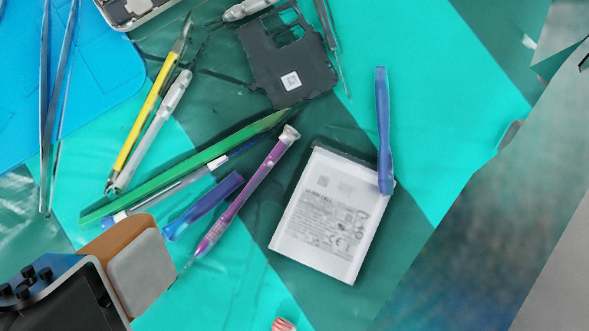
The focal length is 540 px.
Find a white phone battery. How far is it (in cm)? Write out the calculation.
Pixel: (336, 195)
Endpoints: (310, 267), (356, 157)
Size in pixels = √((356 - 310)² + (267 - 157)²) = 119 px
Physical size ≈ 7.0 cm
Distance from the camera = focal length × physical size / size in pixels = 540 × 7.0 / 119 = 31.8 cm
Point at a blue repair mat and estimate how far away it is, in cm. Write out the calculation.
Pixel: (91, 73)
Endpoints: (64, 71), (143, 86)
Size in pixels = √((143 - 64)² + (86 - 71)²) = 80 px
Physical size ≈ 5.1 cm
Distance from the camera = focal length × physical size / size in pixels = 540 × 5.1 / 80 = 34.4 cm
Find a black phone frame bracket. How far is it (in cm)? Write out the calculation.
Pixel: (303, 71)
Endpoints: (260, 16), (306, 99)
Size in pixels = √((306 - 260)² + (99 - 16)²) = 95 px
Physical size ≈ 6.2 cm
Distance from the camera = focal length × physical size / size in pixels = 540 × 6.2 / 95 = 35.2 cm
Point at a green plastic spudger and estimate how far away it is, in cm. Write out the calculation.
Pixel: (149, 188)
Endpoints: (78, 224), (291, 109)
Size in pixels = √((291 - 78)² + (224 - 109)²) = 242 px
Physical size ≈ 14.3 cm
Distance from the camera = focal length × physical size / size in pixels = 540 × 14.3 / 242 = 31.9 cm
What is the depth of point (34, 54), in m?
0.338
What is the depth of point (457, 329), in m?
0.042
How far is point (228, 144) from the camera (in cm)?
32.2
